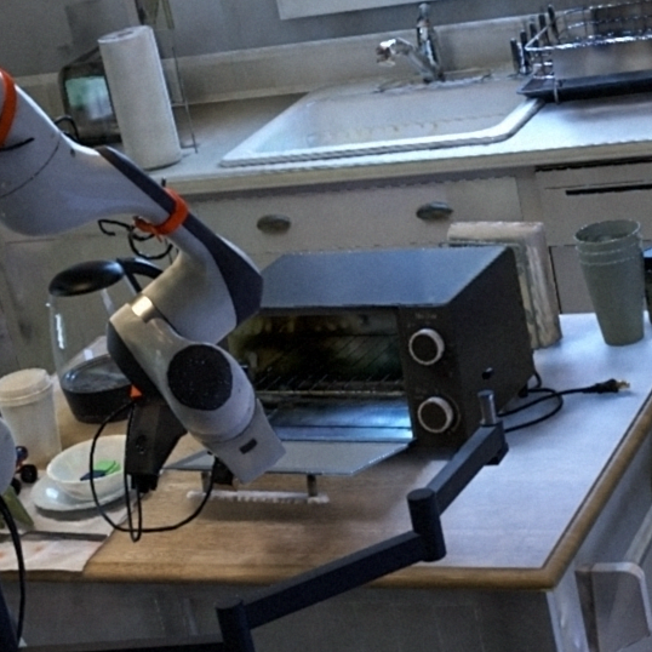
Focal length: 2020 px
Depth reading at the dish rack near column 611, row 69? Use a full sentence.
The estimated depth of the dish rack near column 611, row 69 from the camera is 396 centimetres.
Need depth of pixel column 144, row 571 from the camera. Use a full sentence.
The estimated depth of pixel column 144, row 571 from the camera is 245 centimetres.
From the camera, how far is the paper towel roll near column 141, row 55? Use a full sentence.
The paper towel roll near column 141, row 55 has a depth from the camera of 416 centimetres.
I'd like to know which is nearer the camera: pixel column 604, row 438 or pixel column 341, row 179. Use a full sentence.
Of pixel column 604, row 438 and pixel column 341, row 179, the camera is closer to pixel column 604, row 438.
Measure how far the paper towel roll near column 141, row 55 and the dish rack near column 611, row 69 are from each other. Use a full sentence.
The direct distance between the paper towel roll near column 141, row 55 and the dish rack near column 611, row 69 works out to 95 centimetres.
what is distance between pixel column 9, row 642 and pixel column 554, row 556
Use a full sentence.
The vector from pixel column 9, row 642 to pixel column 554, row 556 has a length of 81 centimetres.
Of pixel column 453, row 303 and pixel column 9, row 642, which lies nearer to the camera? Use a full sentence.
Between pixel column 453, row 303 and pixel column 9, row 642, the one that comes first in depth is pixel column 9, row 642.
